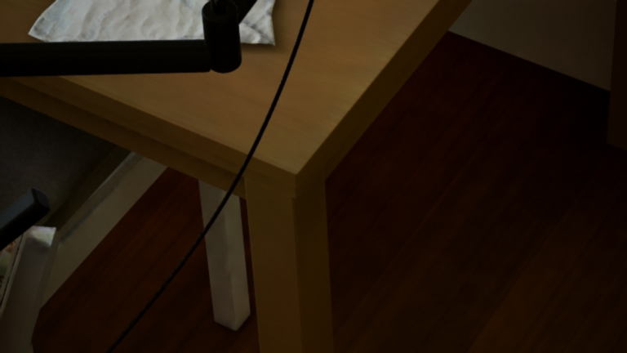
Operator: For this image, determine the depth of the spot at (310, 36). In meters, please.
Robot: around 2.21 metres
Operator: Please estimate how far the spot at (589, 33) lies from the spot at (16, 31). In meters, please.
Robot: around 1.13 metres
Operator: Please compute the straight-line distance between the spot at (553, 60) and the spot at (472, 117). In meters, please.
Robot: around 0.15 metres
